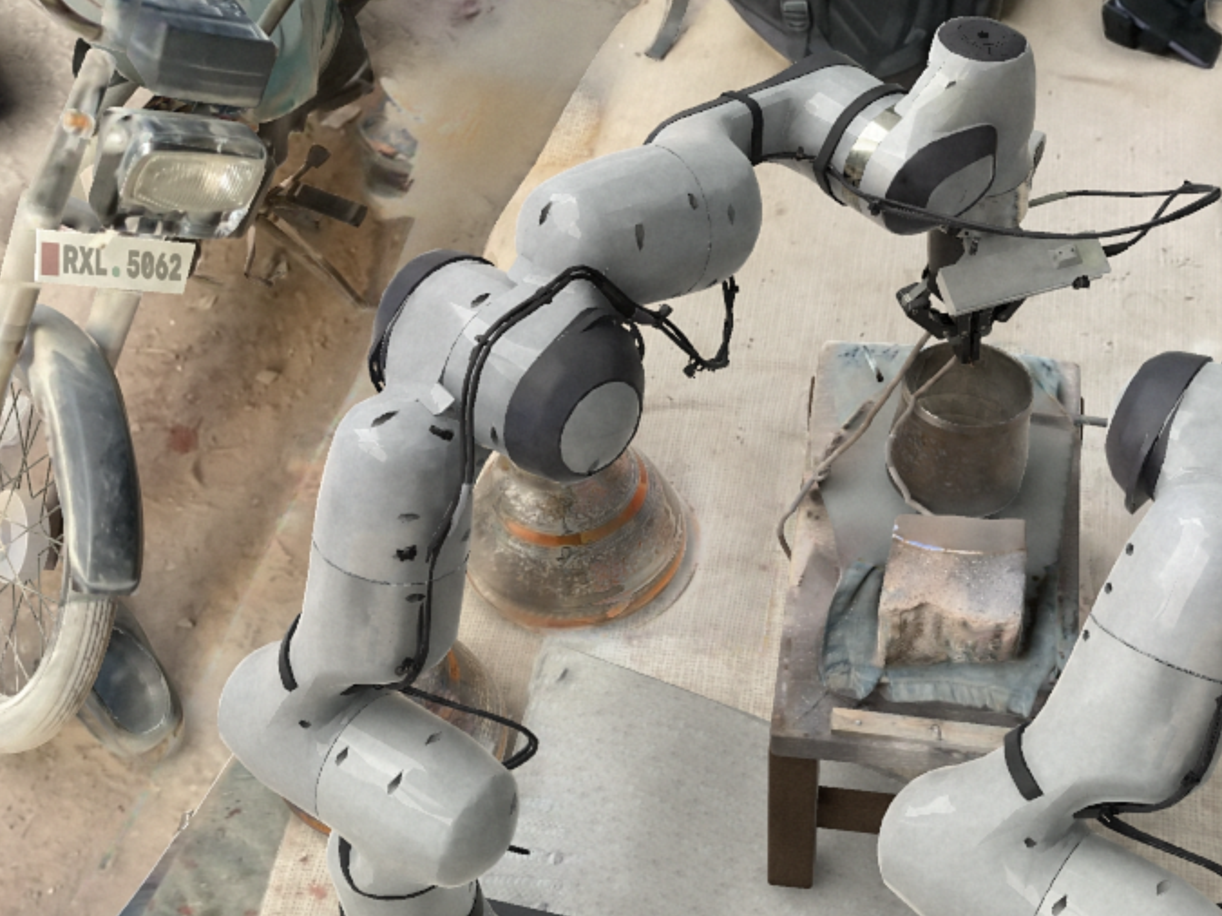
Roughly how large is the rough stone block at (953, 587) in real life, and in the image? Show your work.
True span ≈ 12.7 cm
Endpoints: (950, 660), (956, 515)
Span in the image = √((956 - 950)² + (660 - 515)²) = 145 px
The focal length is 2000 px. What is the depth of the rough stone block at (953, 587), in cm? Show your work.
Depth = focal length · true span / span in the image = 2000 · 12.7 / 145 = 175.2 cm
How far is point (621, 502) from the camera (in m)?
2.162
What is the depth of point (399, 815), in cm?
140.6
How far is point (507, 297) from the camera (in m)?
1.346
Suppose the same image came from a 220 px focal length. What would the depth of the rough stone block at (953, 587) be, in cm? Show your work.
Depth = focal length · true span / span in the image = 220 · 12.7 / 145 = 19.3 cm
